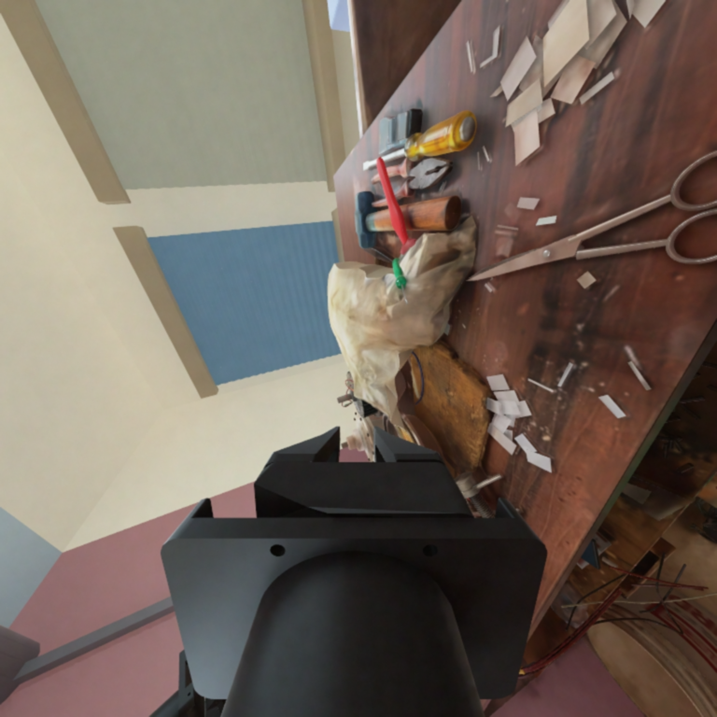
1. Project the fingertip-to-paper slip seen at 570,42 vector onto the approach axis: how long is it in inches? Number only.
1.4
2. Project the fingertip-to-translucent plastic bag seen at 371,319 vector onto the approach axis: how long is it in inches? Number only.
8.8
3. Project the fingertip-to-pliers seen at 419,172 vector onto the approach axis: how long is it in inches? Number only.
7.7
4. Project the fingertip-to-cardboard sheet seen at 456,400 vector onto the approach axis: how long is it in inches? Number only.
7.0
5. Project the fingertip-to-yellow handled screwdriver seen at 455,129 vector onto the approach axis: how long is it in inches? Number only.
4.5
6. Project the fingertip-to-pixel 334,284 vector onto the approach axis: how long is it in inches? Number only.
12.4
